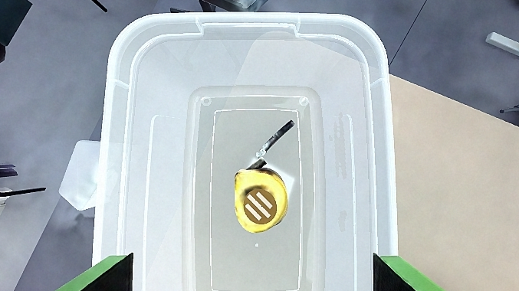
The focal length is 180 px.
Would the tool's pointing direction hit within 10 millimeters of the tape measure near [254, 216]?
1: Yes
2: No
=> 2: No
In the gripper's frame, where vertically is point [484, 168] compared with the gripper's line of pointing?
1: up 25 millimeters
2: down 25 millimeters
=> 1: up 25 millimeters
How far is point [251, 178] from the end of the gripper fingers?
1: 75 millimeters
2: 123 millimeters
=> 2: 123 millimeters
Advance the TCP 200 millimeters along its approach direction: would it remain short of the tape measure near [254, 216]?
1: Yes
2: No
=> 2: No
